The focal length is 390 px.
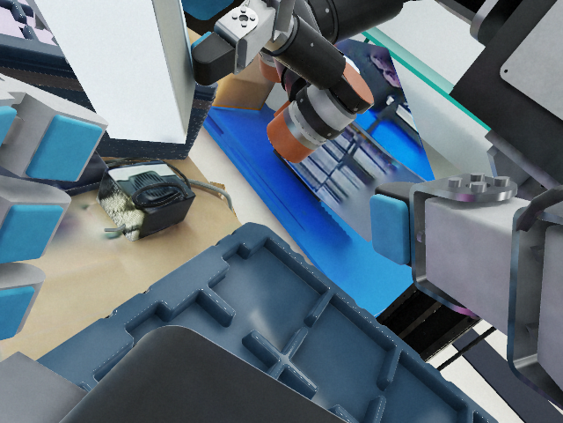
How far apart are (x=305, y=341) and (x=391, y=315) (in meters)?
0.636

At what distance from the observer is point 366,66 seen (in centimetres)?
157.0

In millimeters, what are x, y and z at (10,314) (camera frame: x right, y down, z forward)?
(-98, 37, 143)

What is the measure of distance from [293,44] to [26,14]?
1.033 feet

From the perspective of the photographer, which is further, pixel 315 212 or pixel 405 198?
pixel 315 212

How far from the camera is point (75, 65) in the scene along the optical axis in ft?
0.675

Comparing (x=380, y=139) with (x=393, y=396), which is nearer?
(x=393, y=396)

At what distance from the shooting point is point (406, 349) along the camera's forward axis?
36.9cm

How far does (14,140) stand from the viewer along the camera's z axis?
0.121m

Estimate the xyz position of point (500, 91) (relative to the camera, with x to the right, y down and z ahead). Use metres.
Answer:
(0.281, -0.153, 0.489)

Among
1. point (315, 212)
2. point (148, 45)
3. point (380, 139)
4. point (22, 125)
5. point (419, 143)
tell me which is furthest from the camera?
point (315, 212)

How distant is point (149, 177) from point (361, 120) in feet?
4.231

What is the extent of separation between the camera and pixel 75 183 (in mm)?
426

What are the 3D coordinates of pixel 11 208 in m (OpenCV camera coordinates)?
(-0.086, -0.001, 0.126)

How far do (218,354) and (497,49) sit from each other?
578 millimetres

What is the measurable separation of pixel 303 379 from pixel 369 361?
3.62 inches

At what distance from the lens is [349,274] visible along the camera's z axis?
6.049 ft

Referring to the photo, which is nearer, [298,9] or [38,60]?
[38,60]

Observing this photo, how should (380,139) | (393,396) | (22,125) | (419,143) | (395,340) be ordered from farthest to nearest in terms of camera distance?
(380,139), (419,143), (395,340), (393,396), (22,125)

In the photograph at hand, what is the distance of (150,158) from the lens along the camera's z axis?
1.820 ft

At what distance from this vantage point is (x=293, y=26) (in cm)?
38.4

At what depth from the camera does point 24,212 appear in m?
0.129

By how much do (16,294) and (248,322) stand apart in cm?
19.9
